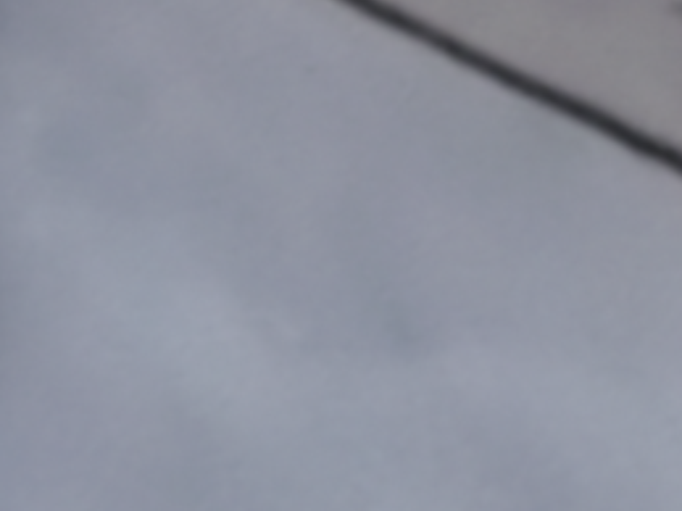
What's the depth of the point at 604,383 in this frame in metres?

About 0.256 m from the camera.

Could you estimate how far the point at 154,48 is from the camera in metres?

About 0.270 m from the camera.

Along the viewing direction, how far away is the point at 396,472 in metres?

Maybe 0.243 m.

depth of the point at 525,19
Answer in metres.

Estimated at 0.287 m.

